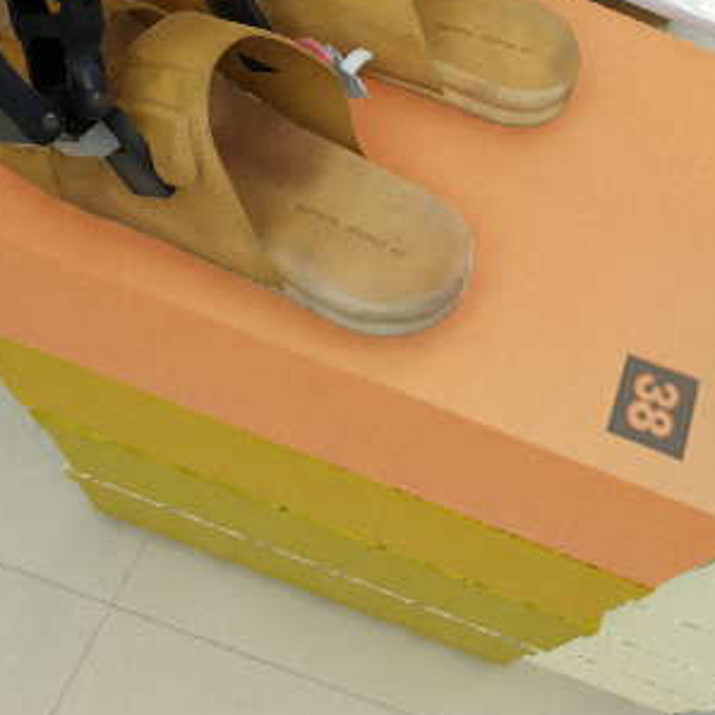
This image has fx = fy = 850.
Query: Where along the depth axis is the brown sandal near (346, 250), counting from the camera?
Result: The distance between the lens and the brown sandal near (346, 250) is 356 millimeters.
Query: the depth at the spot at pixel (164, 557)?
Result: From where the picture was taken, the spot at pixel (164, 557) is about 846 millimeters away.
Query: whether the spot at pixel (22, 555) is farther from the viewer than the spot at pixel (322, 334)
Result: yes
